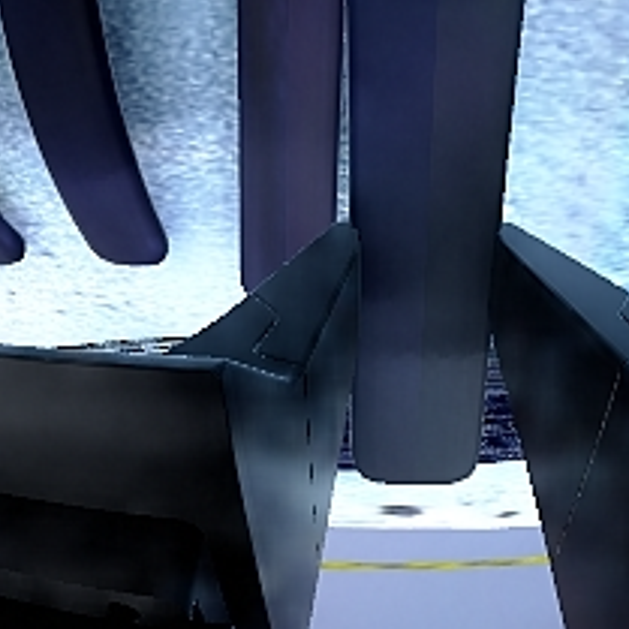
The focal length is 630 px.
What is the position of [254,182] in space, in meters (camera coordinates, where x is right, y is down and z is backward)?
(-0.015, -0.032, -0.152)

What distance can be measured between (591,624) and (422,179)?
0.221ft

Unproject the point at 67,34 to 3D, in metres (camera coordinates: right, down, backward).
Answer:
(-0.055, -0.059, -0.121)

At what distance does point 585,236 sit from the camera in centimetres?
17.1

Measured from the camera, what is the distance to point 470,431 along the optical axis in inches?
4.46

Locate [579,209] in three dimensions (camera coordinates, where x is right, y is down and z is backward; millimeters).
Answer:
(74, -28, -165)

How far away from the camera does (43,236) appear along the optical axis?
0.618 ft

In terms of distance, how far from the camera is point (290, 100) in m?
0.140

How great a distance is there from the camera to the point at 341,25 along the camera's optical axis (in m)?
0.129

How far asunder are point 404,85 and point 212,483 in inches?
2.50

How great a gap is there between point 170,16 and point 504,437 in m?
0.175

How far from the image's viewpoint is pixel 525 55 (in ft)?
0.447

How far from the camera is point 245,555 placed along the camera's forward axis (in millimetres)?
47

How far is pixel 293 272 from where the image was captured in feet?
0.273

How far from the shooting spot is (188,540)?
44mm
